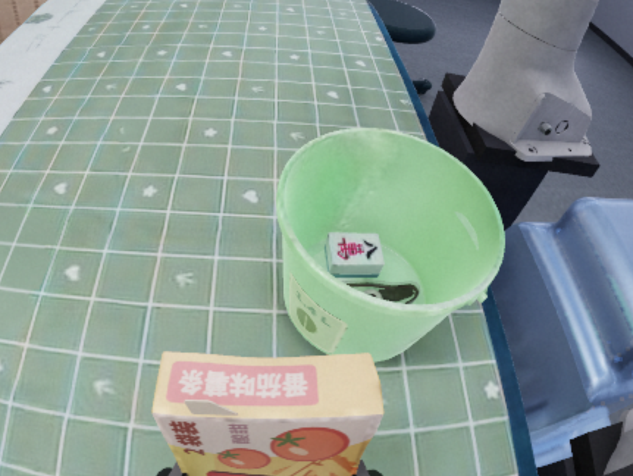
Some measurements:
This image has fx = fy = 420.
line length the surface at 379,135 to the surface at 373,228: 9.5 cm.
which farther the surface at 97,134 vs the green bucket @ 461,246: The surface at 97,134.
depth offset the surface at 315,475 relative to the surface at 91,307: -14.9 cm.
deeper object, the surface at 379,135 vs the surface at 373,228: The surface at 373,228.
